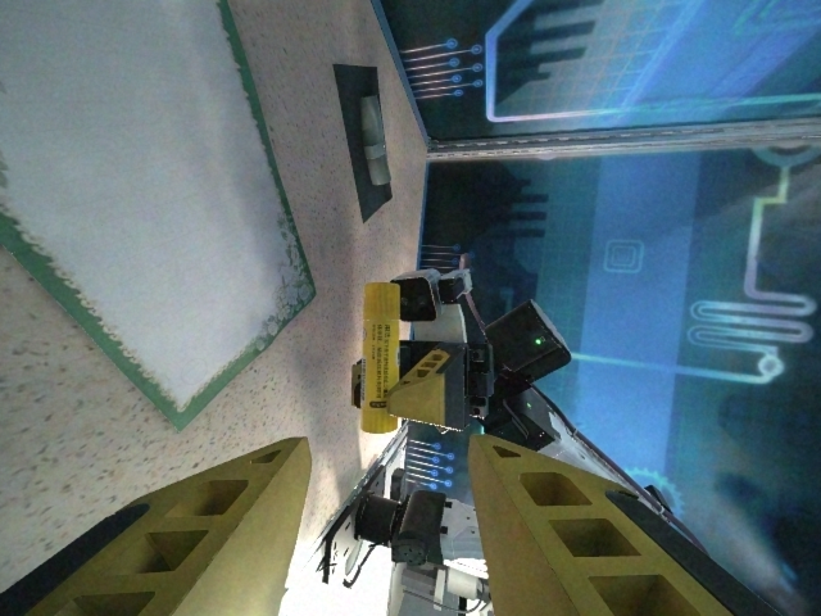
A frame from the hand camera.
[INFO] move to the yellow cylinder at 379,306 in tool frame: 1.0 centimeters left, 0.3 centimeters up, 10.8 centimeters forward
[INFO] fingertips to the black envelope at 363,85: 44.0 centimeters
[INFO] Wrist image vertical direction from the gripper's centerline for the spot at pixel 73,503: Down
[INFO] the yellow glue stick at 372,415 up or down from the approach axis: Down
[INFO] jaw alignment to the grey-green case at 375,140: 2.7 centimeters left, 13.1 centimeters up
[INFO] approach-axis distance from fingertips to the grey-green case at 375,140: 36.9 centimeters
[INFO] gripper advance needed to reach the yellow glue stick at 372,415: 7.6 centimeters
